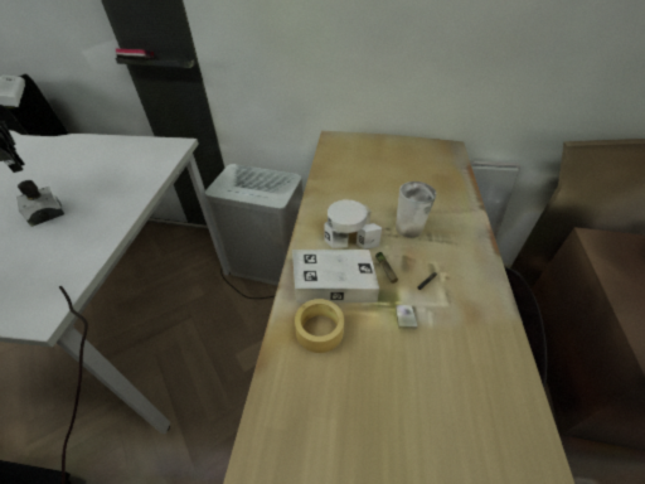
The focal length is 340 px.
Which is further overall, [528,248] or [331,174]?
[528,248]

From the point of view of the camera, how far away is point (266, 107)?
4.476 feet

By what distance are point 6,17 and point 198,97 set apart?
0.770m

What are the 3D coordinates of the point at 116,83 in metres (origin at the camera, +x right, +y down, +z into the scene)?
(-0.865, -0.664, 1.429)

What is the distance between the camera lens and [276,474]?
0.541 m

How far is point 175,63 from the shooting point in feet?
4.159

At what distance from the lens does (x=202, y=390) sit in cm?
131.1

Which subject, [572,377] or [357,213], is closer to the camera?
[357,213]

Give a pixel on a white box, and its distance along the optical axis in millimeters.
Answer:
[360,286], 737 millimeters

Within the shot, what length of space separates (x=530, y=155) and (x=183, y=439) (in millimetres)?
1619

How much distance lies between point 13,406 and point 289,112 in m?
1.530

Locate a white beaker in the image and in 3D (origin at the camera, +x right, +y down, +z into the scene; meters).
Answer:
(422,198), at (0.265, -0.115, 0.902)

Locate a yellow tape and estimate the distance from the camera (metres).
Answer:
(321, 306), 0.724 metres

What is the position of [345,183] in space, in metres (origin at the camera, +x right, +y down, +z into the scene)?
(0.075, -0.189, 1.099)

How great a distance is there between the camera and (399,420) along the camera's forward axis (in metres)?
0.596

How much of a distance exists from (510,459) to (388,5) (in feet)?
3.893

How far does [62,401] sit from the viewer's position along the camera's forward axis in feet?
4.223

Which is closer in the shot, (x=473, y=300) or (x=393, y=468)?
(x=393, y=468)

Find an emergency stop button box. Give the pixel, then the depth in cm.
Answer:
(47, 203), 89.5 cm

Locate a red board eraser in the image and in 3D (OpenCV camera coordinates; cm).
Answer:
[137, 54], at (-68.6, -69.6, 126.6)

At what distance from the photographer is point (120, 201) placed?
97.4 cm

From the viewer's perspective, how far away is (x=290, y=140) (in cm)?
144.5

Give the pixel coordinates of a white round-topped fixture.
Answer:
[339, 228]
